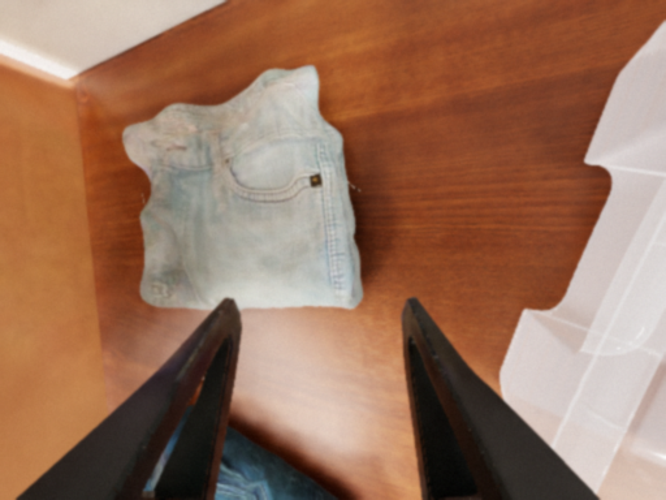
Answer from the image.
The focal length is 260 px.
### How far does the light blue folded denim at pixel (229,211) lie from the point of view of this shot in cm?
It's roughly 24.6 centimeters from the lens.

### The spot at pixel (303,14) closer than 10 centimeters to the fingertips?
No.

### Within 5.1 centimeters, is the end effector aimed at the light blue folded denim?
No.

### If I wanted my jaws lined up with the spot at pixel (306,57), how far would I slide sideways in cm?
Maybe 1.9 centimeters to the left.

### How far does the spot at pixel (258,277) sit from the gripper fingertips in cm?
Close to 13.1 centimeters.

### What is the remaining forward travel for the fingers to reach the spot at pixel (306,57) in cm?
Close to 23.5 centimeters.

